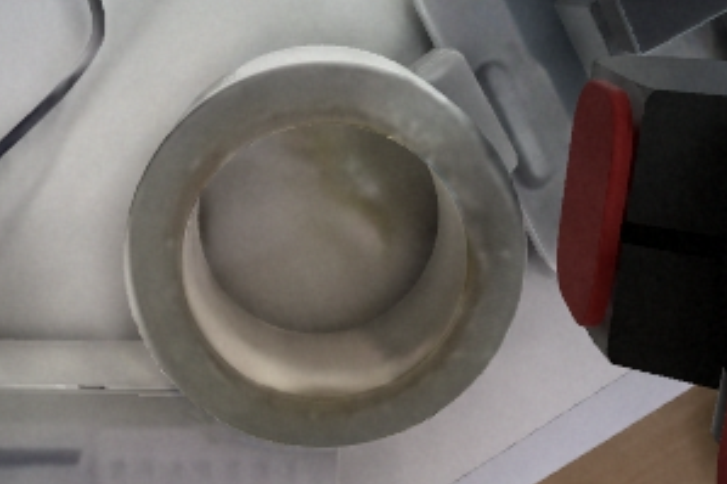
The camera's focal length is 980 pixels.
1. What does the tape roll measure across? Tell me briefly.
The width of the tape roll is 4.1 inches.
2. How far does the tape roll lie from the point of view of this shot? Tell me briefly.
The depth at the tape roll is 9.9 inches.
